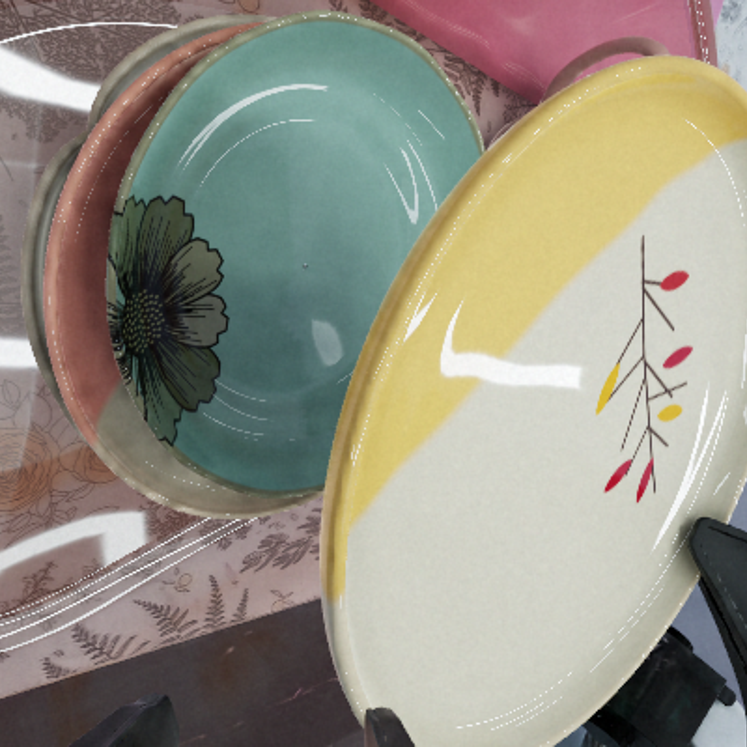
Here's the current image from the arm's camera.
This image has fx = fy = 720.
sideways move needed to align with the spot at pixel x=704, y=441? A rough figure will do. right: 15 cm
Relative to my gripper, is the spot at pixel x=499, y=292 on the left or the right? right
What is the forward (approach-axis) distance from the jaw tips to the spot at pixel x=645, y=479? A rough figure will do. ~12 cm
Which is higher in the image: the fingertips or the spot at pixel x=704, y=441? the spot at pixel x=704, y=441
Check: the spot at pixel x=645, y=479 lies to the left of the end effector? no
